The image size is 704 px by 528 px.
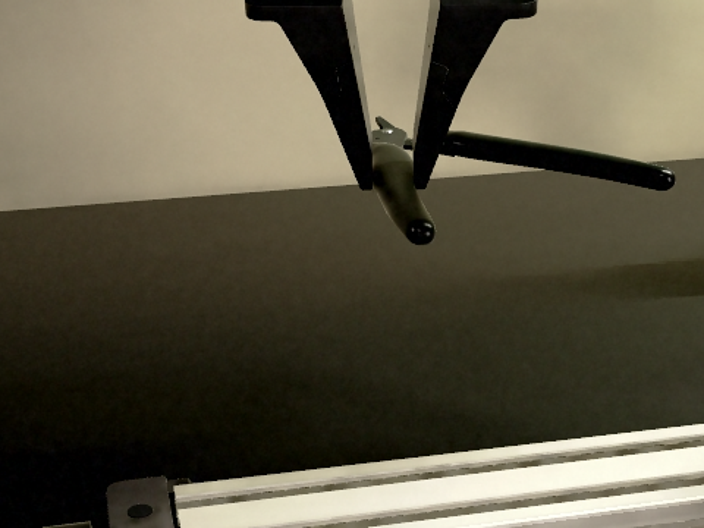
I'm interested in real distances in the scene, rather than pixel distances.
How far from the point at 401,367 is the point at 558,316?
78 millimetres

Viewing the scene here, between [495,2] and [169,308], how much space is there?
0.724 feet

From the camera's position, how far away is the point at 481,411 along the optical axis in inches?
18.75

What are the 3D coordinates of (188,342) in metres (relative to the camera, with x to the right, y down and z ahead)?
(-0.063, 0.030, 0.534)

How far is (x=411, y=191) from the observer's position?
43.1 cm

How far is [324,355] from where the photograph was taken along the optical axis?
52.1 cm

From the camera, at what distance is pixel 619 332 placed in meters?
0.536

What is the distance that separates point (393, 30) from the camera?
73.0cm

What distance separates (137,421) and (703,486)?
7.80 inches

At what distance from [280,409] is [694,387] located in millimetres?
146

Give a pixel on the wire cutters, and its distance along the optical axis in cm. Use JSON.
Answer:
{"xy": [602, 167], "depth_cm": 45.3}

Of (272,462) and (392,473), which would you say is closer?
(392,473)

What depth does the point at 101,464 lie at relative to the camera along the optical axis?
1.468ft

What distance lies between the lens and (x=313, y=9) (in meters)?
0.403

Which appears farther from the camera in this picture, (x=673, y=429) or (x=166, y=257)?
(x=166, y=257)

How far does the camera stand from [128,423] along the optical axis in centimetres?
47.3

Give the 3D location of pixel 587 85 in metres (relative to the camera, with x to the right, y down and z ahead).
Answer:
(0.130, -0.098, 0.763)

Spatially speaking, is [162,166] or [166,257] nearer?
[166,257]
